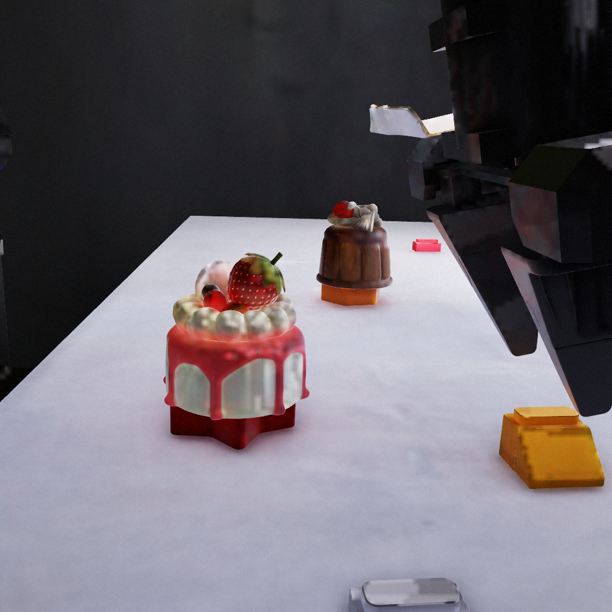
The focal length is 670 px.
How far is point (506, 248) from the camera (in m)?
0.215
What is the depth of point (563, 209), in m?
0.168
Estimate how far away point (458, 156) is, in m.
0.253
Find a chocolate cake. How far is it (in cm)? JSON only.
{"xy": [354, 230], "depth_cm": 53.3}
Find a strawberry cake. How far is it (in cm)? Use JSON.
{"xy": [251, 346], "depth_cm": 28.6}
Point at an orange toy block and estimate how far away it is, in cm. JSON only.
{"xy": [550, 431], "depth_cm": 27.9}
